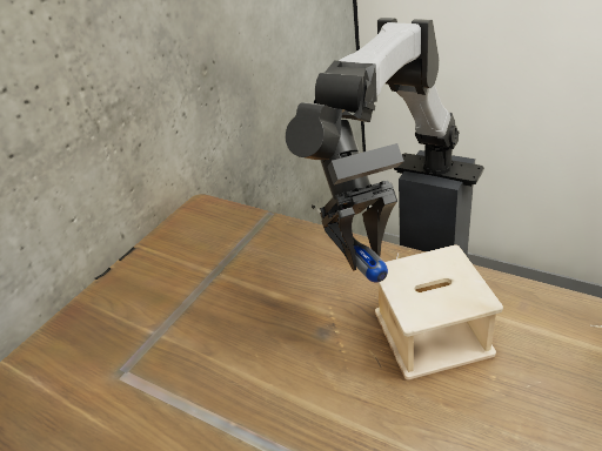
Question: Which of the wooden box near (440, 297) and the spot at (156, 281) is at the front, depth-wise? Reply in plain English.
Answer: The wooden box near (440, 297) is closer to the camera.

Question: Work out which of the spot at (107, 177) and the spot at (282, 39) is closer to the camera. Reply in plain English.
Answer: That's the spot at (107, 177).

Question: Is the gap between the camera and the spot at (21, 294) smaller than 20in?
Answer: no

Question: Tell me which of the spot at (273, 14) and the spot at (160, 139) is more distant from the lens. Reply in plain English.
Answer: The spot at (273, 14) is further.

